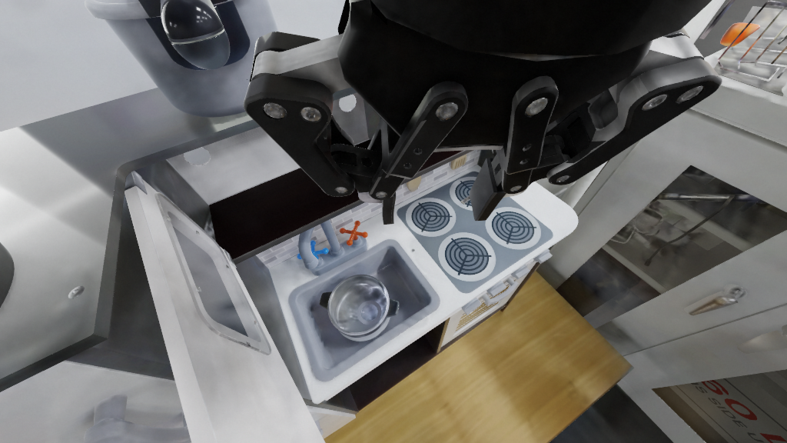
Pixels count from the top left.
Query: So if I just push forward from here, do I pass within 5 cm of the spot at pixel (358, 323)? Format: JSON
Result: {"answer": false}
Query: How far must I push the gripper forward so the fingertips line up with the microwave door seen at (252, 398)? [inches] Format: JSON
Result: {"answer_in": 1.4}
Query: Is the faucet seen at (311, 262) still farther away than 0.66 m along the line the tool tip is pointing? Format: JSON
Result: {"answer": false}
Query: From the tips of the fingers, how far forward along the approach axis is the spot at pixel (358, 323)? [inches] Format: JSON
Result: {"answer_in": 17.1}
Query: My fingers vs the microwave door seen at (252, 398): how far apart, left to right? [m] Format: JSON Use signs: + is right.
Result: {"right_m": -0.112}
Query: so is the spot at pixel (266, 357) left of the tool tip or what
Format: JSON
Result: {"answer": true}
